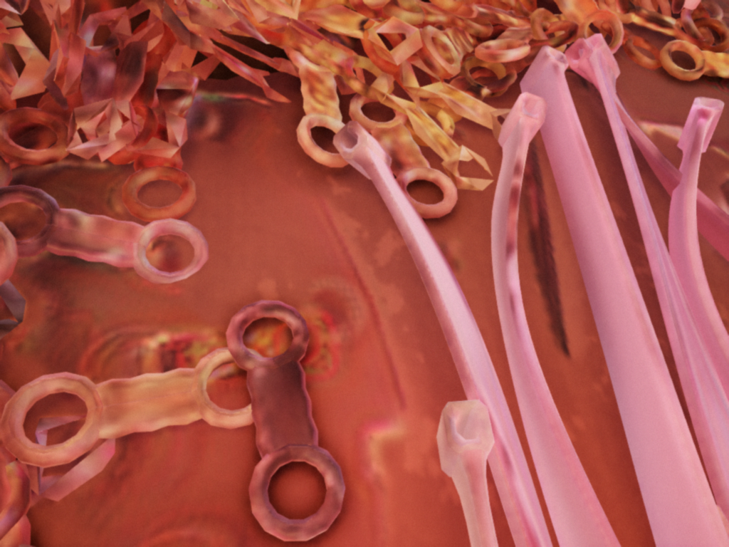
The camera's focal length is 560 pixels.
The dark double-ring connector at (286, 436) lies at roughly 12.7 cm from the camera.
Measured in 3D, the distance from the dark double-ring connector at (286, 436) to the surface at (564, 149) is 12.3 cm.
Along the camera's viewing axis, the surface at (608, 325) is 14.1 cm out.
